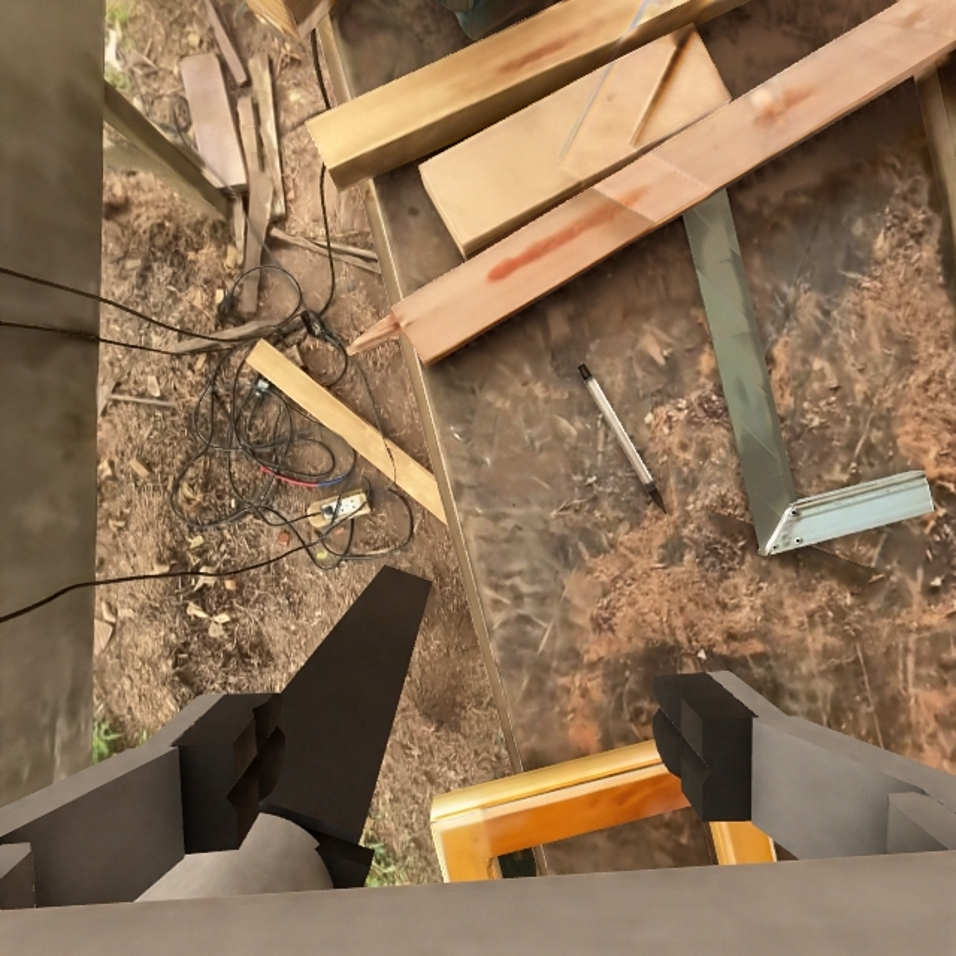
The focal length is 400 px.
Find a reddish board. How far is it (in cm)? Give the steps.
Location: (442, 303)
Edges: (640, 158), (676, 217)
Size in pixels = sqrt((676 - 640)^2 + (217 - 158)^2) = 69 px
Physical size ≈ 5.2 cm
Distance = focal length * physical size / size in pixels = 400 * 5.2 / 69 = 30.1 cm
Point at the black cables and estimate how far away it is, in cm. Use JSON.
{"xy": [262, 390], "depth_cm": 111.4}
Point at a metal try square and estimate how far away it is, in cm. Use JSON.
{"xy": [771, 480], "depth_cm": 34.5}
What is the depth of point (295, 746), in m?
0.41
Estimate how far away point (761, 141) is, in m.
0.30
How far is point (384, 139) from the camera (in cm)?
30.3
